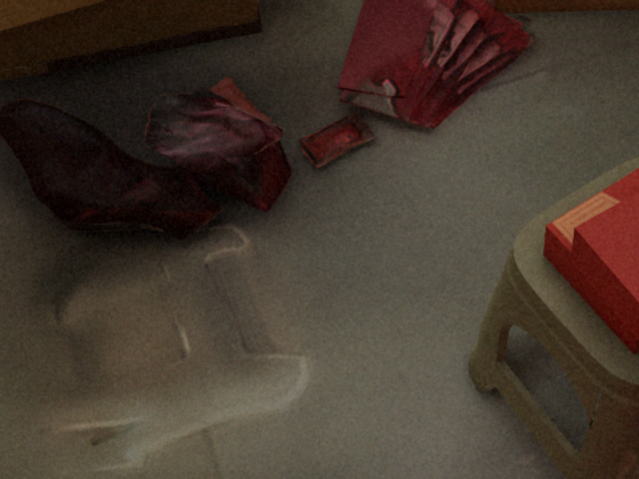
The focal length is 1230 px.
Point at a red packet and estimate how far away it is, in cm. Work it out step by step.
Location: (345, 140)
Edge pixels: (305, 155), (367, 124)
Span in the image = √((367 - 305)² + (155 - 124)²) = 69 px
True span ≈ 9.9 cm
Depth = focal length · true span / span in the image = 1230 · 9.9 / 69 = 176.5 cm
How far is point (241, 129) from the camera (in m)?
1.613
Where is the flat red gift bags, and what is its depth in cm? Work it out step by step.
Location: (374, 56)
Edge pixels: (352, 34), (420, 54)
Span in the image = √((420 - 352)² + (54 - 34)²) = 71 px
True span ≈ 10.6 cm
Depth = focal length · true span / span in the image = 1230 · 10.6 / 71 = 183.6 cm
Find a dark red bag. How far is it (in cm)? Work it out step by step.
Location: (97, 194)
Edge pixels: (72, 231), (116, 143)
Span in the image = √((116 - 72)² + (231 - 143)²) = 98 px
True span ≈ 14.0 cm
Depth = focal length · true span / span in the image = 1230 · 14.0 / 98 = 175.7 cm
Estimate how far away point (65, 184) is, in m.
1.659
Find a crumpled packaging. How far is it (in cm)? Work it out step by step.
Location: (211, 127)
Edge pixels: (150, 107), (288, 181)
Span in the image = √((288 - 150)² + (181 - 107)²) = 157 px
True span ≈ 21.6 cm
Depth = focal length · true span / span in the image = 1230 · 21.6 / 157 = 169.2 cm
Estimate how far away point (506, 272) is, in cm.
130.0
